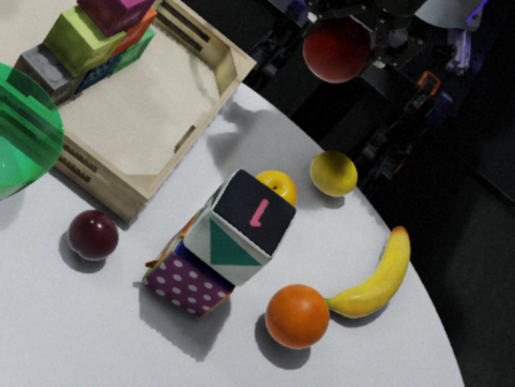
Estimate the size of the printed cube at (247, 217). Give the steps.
Real span ≈ 10.2 cm
Edges: (209, 266), (271, 188)
Apparent span = √((271 − 209)² + (266 − 188)²) = 100 px
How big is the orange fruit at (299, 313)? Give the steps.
Real span ≈ 6.9 cm
Edges: (275, 338), (320, 293)
Apparent span = √((320 − 275)² + (338 − 293)²) = 64 px
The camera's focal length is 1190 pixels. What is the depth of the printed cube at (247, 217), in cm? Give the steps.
Depth = focal length × real span ÷ apparent span = 1190 × 10.2 ÷ 100 = 121.4 cm
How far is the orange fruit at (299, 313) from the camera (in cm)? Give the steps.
Depth = focal length × real span ÷ apparent span = 1190 × 6.9 ÷ 64 = 128.3 cm
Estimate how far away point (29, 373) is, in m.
1.16
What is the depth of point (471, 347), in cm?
254.6
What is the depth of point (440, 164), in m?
2.80
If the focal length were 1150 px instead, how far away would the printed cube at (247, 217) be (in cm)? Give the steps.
Depth = focal length × real span ÷ apparent span = 1150 × 10.2 ÷ 100 = 117.3 cm
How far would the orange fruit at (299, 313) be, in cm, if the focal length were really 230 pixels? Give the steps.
Depth = focal length × real span ÷ apparent span = 230 × 6.9 ÷ 64 = 24.8 cm
